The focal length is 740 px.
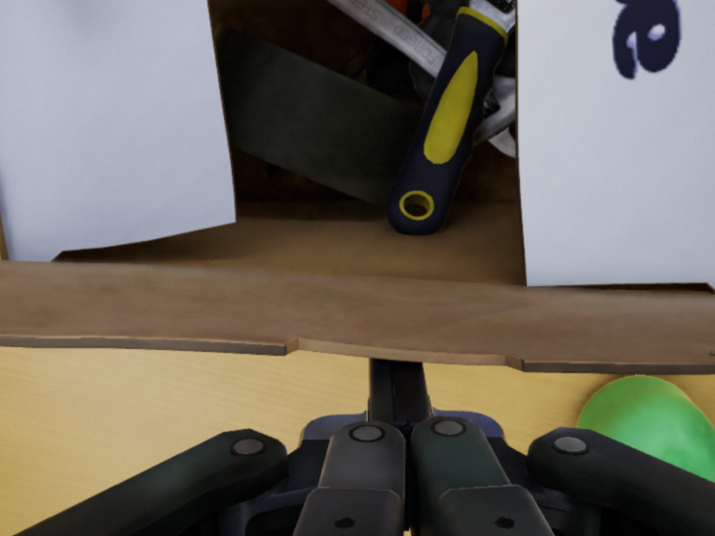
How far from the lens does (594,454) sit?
4.34 inches

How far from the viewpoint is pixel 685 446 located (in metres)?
0.420

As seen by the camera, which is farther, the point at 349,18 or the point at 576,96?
the point at 349,18

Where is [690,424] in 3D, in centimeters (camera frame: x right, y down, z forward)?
(19.2, 9.0, 42.5)

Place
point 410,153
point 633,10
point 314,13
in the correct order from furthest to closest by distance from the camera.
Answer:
point 314,13 → point 410,153 → point 633,10

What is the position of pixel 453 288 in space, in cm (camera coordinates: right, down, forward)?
(2.8, 0.6, 21.5)

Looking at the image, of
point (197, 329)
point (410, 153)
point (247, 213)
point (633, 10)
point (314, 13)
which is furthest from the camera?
point (314, 13)

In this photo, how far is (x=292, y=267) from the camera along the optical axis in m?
0.249

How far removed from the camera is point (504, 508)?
92mm

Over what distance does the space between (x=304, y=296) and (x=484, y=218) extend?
0.199 metres

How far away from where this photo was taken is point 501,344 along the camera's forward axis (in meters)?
0.156

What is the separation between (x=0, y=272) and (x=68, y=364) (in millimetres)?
300

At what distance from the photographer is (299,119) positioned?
1.054 feet

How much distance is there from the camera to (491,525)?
0.088m

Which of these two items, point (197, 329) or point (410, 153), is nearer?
point (197, 329)

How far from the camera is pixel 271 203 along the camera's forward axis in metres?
0.442

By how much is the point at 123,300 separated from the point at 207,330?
1.61 inches

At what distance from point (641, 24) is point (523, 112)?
0.137ft

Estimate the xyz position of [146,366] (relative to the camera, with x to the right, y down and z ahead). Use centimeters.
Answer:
(-13.9, 6.5, 48.6)

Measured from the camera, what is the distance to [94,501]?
0.328 ft

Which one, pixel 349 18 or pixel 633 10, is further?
pixel 349 18

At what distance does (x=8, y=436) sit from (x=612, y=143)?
0.444 meters

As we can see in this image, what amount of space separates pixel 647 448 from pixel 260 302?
320 mm
